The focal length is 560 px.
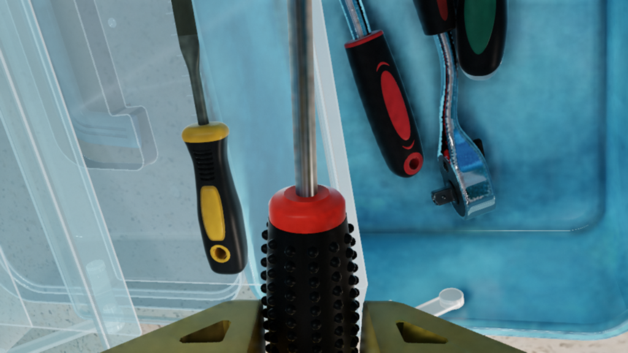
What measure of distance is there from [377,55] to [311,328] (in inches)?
7.08

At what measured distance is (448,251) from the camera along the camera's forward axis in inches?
10.48

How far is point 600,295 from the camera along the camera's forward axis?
0.707ft

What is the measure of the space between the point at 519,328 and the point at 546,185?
0.253ft

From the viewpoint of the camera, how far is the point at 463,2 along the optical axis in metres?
0.217

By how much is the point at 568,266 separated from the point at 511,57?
0.092 m

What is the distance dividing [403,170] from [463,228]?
4.9cm

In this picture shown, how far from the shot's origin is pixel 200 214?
0.701 feet

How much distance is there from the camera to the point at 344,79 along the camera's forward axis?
26.8 centimetres

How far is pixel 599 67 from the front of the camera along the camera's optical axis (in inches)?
9.08

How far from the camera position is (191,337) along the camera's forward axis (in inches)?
2.82

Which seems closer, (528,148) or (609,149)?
(609,149)

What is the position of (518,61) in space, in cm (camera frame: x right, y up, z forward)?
(8.7, 4.9, 24.0)

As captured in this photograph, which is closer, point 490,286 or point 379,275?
point 490,286

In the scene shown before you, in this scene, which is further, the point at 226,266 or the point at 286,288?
the point at 226,266

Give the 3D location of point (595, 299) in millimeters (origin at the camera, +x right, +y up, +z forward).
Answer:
(108, -47, 215)

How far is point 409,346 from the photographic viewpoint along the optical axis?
67mm
